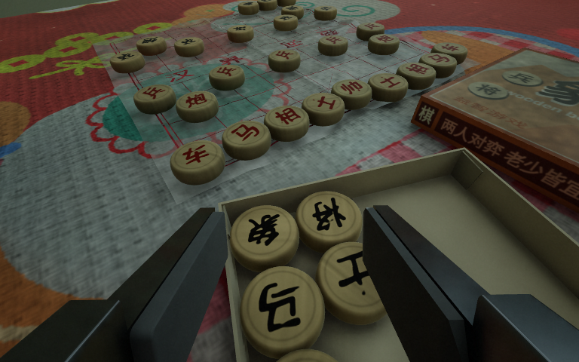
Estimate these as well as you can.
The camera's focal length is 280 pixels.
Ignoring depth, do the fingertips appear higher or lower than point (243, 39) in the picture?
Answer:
lower
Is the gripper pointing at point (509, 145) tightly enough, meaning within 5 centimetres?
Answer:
no
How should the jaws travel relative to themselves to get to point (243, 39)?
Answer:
left 5.0 centimetres, up 10.0 centimetres, forward 25.0 centimetres
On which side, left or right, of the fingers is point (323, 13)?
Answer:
right
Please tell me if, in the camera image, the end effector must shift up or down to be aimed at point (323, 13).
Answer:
up
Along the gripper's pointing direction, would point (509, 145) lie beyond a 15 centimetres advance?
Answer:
no
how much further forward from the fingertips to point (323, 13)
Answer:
30.4 centimetres
